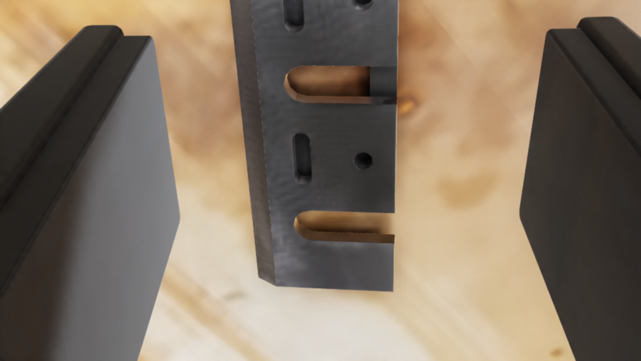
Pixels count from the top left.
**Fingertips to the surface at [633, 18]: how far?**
Approximately 6.6 cm.

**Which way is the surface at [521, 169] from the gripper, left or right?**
Right.

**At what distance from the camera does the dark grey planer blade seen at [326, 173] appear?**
Approximately 12.4 cm.

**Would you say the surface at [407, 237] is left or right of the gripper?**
Right.

